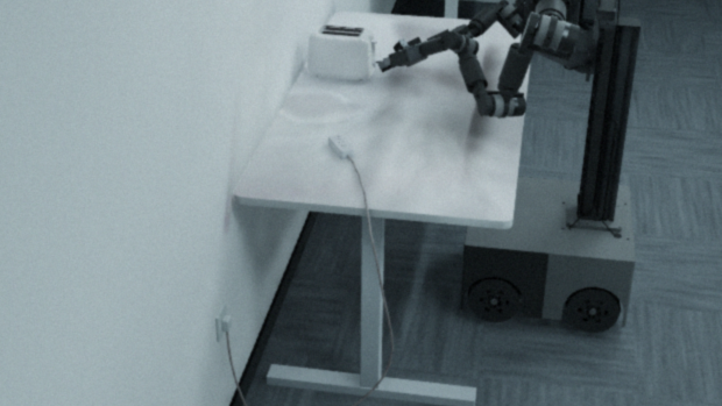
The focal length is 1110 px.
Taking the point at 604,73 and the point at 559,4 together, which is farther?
the point at 604,73

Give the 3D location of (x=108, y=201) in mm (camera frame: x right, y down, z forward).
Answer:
(-511, -2, 2255)

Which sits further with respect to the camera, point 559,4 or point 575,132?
point 575,132

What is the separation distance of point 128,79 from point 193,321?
2.823ft

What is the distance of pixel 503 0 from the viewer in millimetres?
4086

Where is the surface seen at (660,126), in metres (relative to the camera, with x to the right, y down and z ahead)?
(1.455, -0.373, 5.405)

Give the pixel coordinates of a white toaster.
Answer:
(331, 43)

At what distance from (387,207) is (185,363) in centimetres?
71.9

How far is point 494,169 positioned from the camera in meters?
3.38

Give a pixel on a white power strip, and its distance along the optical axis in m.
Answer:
(338,141), 3.473 m

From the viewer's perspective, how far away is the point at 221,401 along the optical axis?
3.33m

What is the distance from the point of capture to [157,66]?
2483 millimetres

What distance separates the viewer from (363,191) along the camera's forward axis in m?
3.21

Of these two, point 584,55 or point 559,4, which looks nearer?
point 559,4

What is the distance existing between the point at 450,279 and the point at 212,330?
1.29 meters

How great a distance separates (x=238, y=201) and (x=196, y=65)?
0.57 m

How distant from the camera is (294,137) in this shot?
356.1 cm

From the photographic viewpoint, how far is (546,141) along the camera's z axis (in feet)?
17.21

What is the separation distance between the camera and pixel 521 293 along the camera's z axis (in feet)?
12.79
